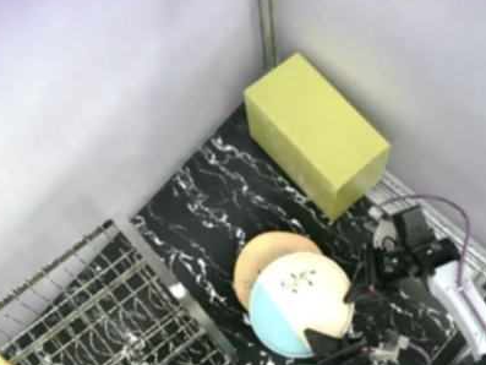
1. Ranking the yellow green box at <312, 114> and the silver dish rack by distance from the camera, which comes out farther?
The yellow green box
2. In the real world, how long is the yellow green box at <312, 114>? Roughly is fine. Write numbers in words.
Thirty-three centimetres
